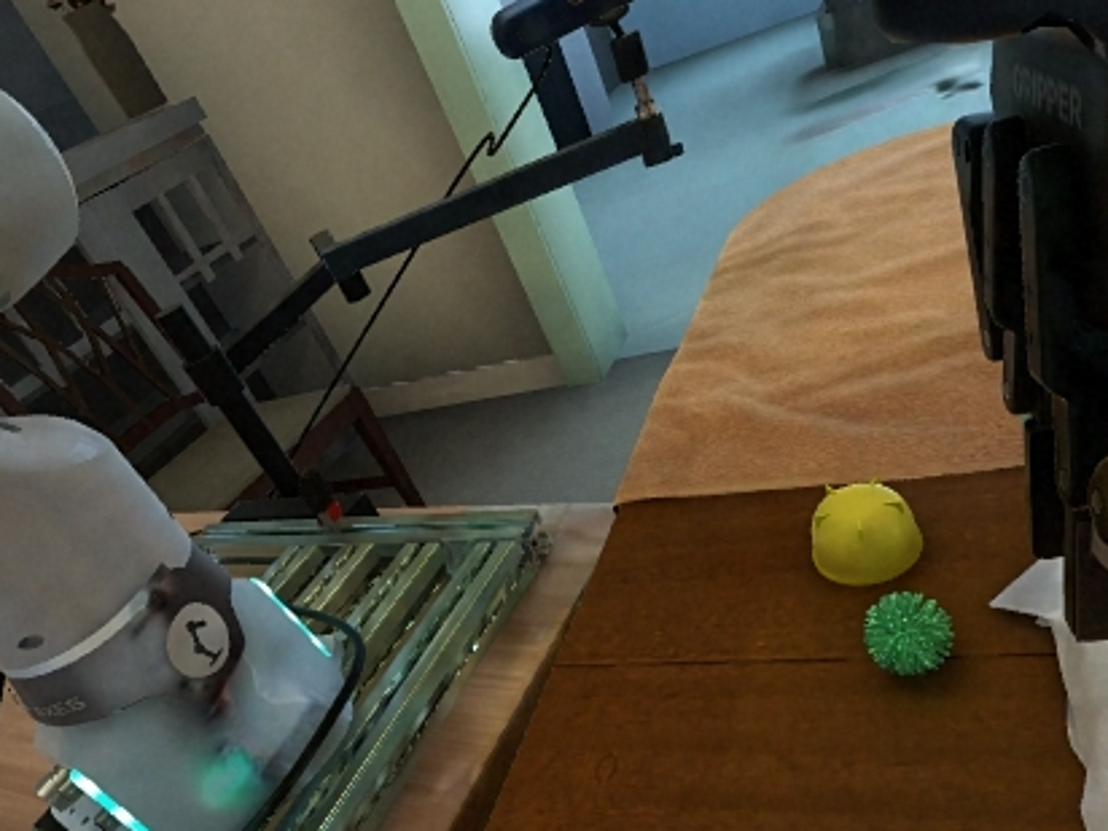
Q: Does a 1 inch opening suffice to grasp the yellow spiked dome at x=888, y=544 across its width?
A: No.
